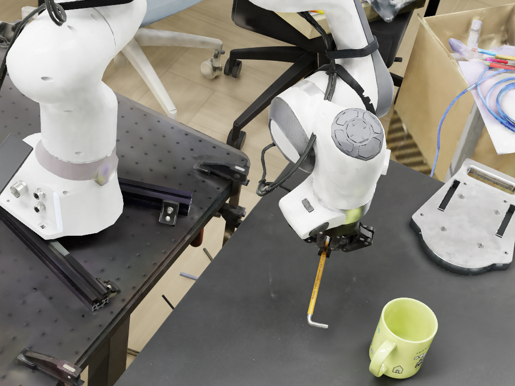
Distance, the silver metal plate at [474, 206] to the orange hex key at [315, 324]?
0.47 m
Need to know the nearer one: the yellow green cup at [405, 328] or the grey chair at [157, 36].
the yellow green cup
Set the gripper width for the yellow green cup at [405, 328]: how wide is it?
0.08 m
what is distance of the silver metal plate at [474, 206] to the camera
1.73 m
